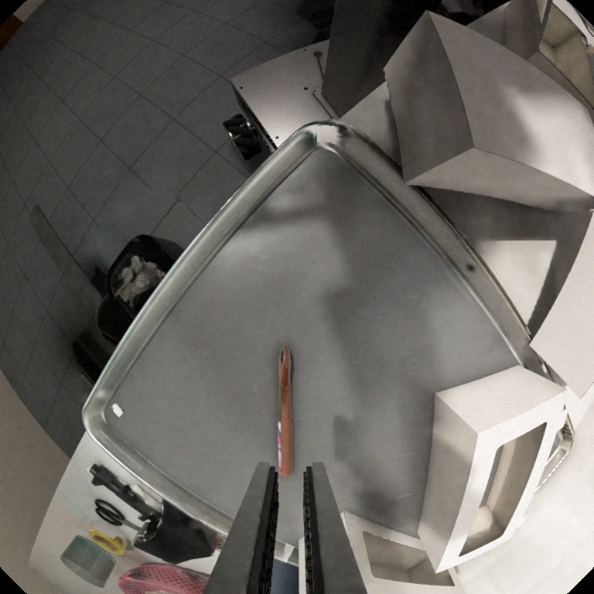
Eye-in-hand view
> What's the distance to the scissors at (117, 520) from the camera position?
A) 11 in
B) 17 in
A)
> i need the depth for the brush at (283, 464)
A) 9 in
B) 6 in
A)
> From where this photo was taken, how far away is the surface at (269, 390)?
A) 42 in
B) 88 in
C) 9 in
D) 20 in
C)
